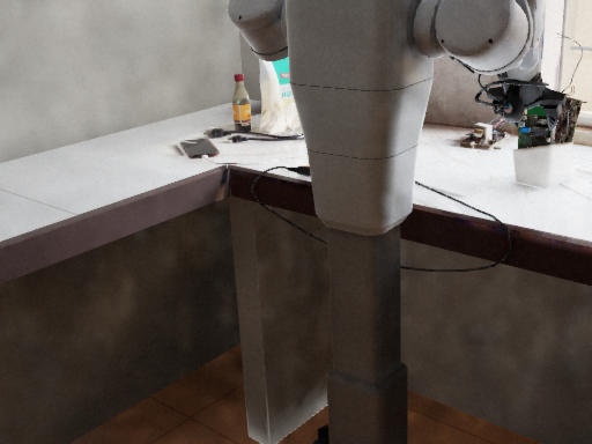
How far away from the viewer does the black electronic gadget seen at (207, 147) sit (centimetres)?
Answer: approximately 194 cm
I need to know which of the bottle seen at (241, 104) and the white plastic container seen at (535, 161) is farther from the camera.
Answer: the bottle
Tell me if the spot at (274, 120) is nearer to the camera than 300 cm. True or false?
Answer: true
